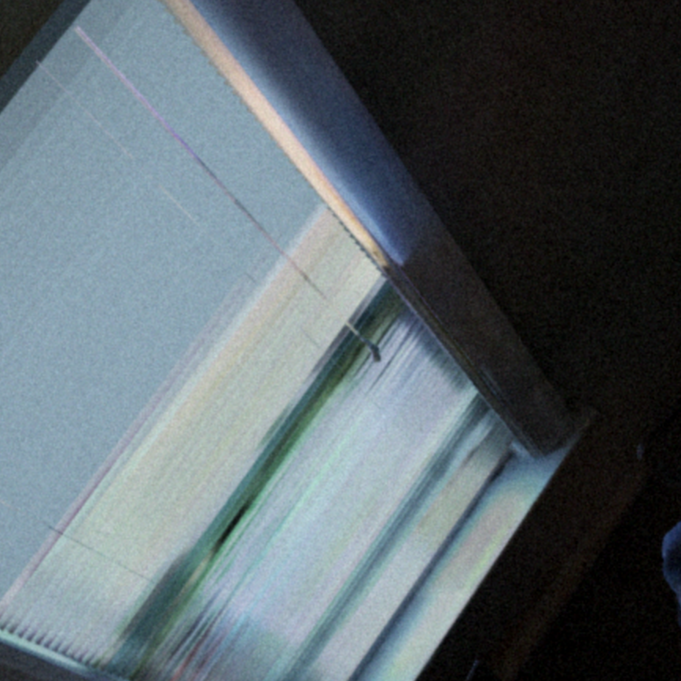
(1) Determine whether the spot at pixel <639, 526> is located at a distance greater than 19 feet from the camera.
Solution: no
(2) What's the depth to the spot at pixel <648, 526>?
Solution: 10.1 feet
(3) Along the viewing direction, how far away is the spot at pixel <571, 609>?
Solution: 10.1 feet
